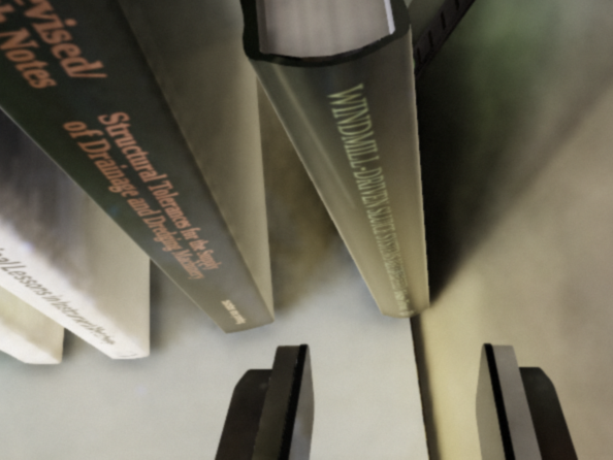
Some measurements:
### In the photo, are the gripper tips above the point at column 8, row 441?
yes

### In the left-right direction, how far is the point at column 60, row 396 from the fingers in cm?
left: 13.0

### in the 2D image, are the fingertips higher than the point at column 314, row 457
yes

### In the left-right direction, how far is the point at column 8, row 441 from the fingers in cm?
left: 14.3

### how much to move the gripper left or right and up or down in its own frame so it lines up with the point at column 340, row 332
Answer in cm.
left: 2.5, then down: 8.9

